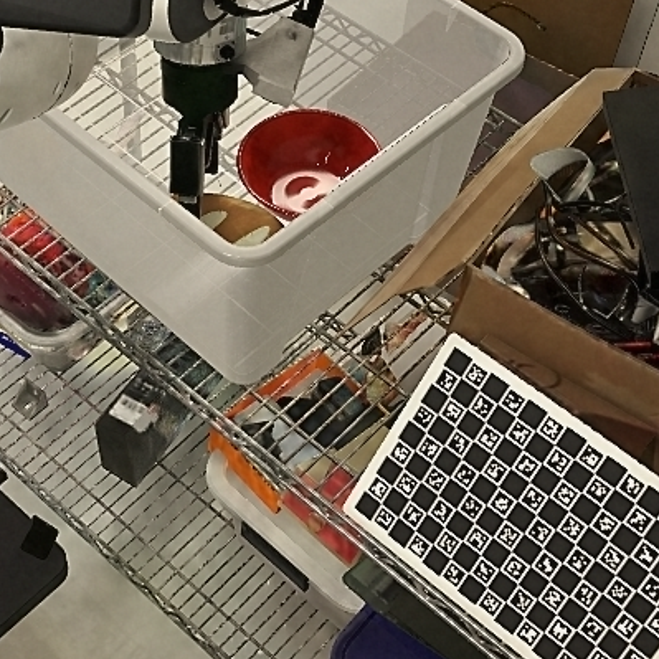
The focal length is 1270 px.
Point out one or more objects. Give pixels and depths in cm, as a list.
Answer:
- checkered calibration board [585, 527]: 108.1 cm

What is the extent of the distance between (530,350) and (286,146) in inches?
17.25

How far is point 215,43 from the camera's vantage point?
1156 mm

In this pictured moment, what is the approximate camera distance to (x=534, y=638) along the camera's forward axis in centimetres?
110.5

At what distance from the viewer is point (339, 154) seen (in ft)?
4.650

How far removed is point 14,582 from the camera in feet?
3.536

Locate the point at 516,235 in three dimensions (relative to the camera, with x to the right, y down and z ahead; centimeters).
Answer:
(16.6, -8.4, 114.1)

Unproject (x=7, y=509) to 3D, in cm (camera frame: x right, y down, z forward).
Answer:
(-28.5, 15.9, 111.7)

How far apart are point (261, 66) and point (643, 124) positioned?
0.350 m

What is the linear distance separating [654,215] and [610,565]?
29.3 centimetres

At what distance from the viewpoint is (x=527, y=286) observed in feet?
3.742

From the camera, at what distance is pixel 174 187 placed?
1.211 metres

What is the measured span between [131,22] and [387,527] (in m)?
0.680

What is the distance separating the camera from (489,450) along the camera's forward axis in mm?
1116

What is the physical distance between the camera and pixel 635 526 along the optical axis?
1.063 meters
